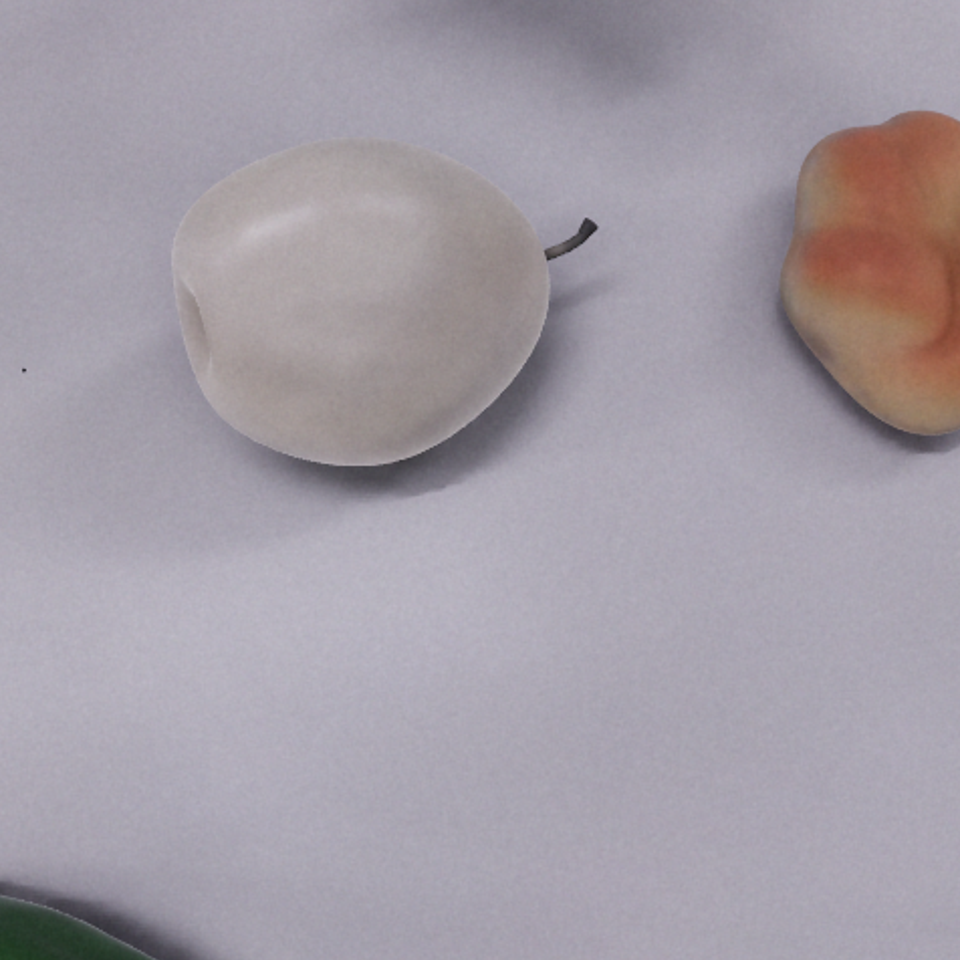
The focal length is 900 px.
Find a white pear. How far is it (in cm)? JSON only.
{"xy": [376, 351], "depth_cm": 18.4}
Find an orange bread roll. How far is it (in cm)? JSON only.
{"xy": [912, 325], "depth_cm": 20.6}
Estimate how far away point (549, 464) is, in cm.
23.6
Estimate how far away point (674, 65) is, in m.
0.280
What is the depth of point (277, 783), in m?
0.211
